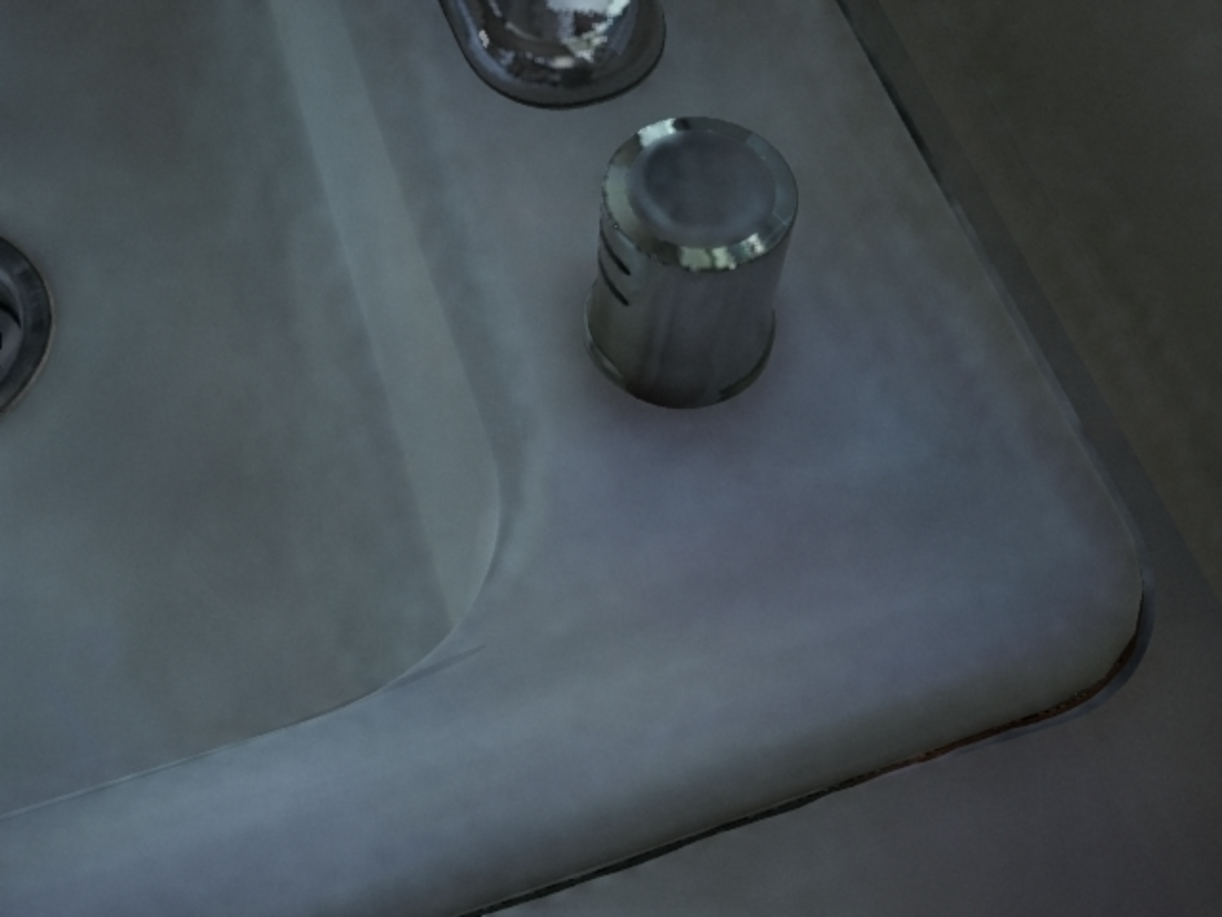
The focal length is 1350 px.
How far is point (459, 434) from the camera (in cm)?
36.2
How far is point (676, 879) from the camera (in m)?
0.277
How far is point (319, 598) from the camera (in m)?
0.496
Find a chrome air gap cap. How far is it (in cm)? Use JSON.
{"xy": [720, 191], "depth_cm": 28.0}
